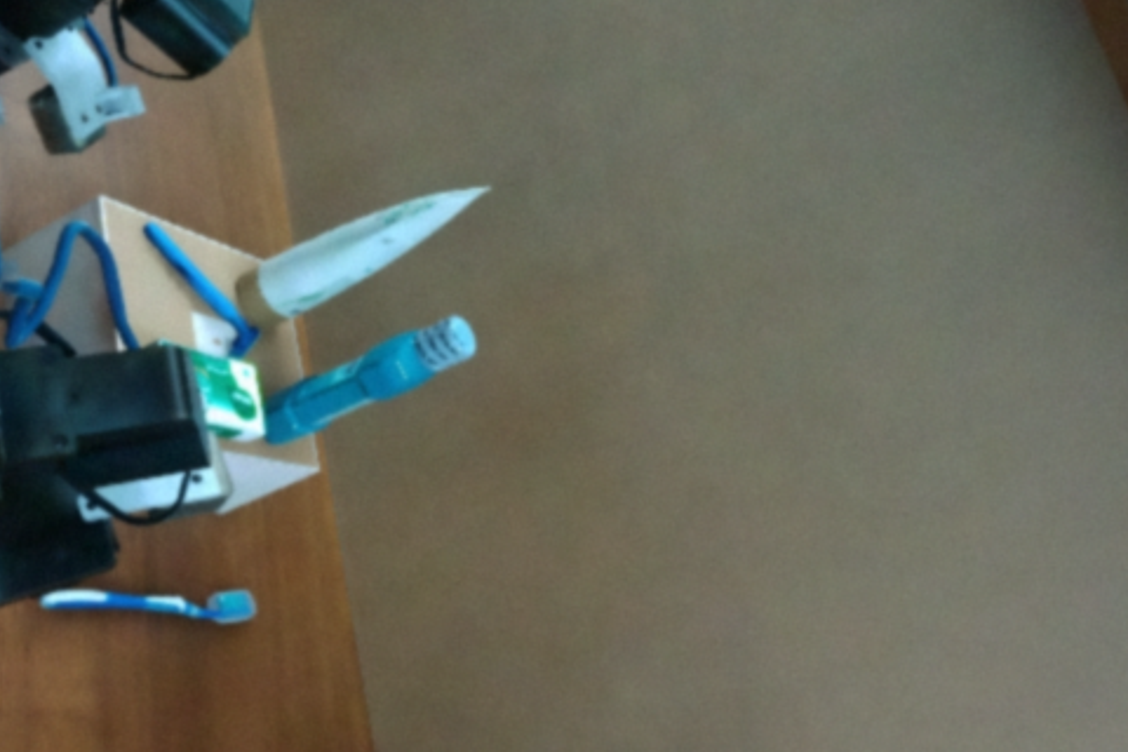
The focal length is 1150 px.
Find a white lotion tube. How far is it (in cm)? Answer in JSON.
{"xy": [318, 269], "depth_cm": 85.6}
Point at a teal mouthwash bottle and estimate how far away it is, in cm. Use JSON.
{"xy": [360, 379], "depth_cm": 81.4}
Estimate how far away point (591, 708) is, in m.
0.922
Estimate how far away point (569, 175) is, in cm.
103.5
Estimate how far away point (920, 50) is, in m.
0.911
